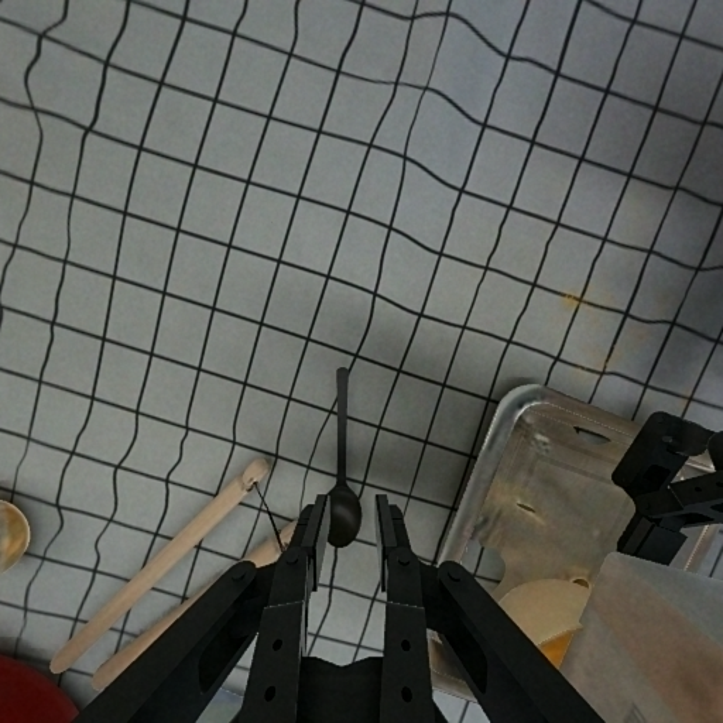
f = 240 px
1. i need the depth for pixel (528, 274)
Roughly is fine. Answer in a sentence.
The depth is 0.18 m.
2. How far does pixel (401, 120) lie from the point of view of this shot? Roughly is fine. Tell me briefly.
About 0.17 m.
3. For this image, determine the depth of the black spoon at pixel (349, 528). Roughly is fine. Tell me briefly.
Roughly 0.19 m.
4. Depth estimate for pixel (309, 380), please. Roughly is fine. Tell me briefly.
Maybe 0.18 m.
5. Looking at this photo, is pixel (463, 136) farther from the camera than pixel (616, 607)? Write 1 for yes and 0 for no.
1
